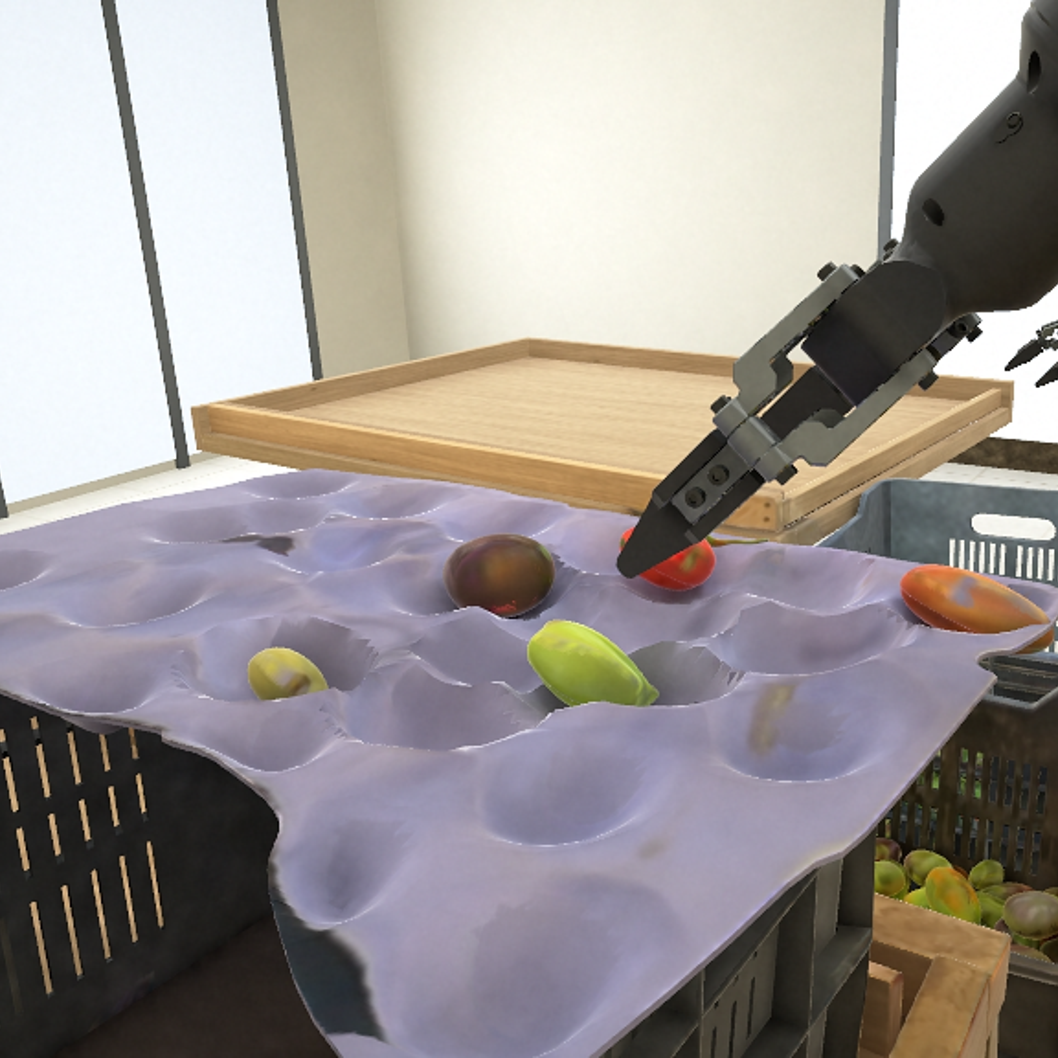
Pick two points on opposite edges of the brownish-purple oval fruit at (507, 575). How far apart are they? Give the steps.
Real span ≈ 4.9 cm
Edges: (442, 575), (554, 575)
Span in pixels = 554 - 442 = 112 px
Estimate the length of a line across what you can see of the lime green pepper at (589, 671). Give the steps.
Real span ≈ 2.9 cm
Edges: (562, 699), (616, 644)
Span in pixels = √((616 - 562)² + (699 - 644)²) = 77 px
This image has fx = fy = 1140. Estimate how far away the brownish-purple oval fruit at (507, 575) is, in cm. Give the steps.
Distance = focal length × real span / span in pixels = 1140 × 4.9 / 112 = 49.9 cm
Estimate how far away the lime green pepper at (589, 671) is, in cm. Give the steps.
Distance = focal length × real span / span in pixels = 1140 × 2.9 / 77 = 42.9 cm
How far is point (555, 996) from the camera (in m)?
0.262
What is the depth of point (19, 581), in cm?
53.0
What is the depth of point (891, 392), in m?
0.298
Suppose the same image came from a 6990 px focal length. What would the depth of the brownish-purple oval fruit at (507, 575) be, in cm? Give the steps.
Distance = focal length × real span / span in pixels = 6990 × 4.9 / 112 = 305.8 cm
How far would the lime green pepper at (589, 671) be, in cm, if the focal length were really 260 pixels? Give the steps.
Distance = focal length × real span / span in pixels = 260 × 2.9 / 77 = 9.8 cm
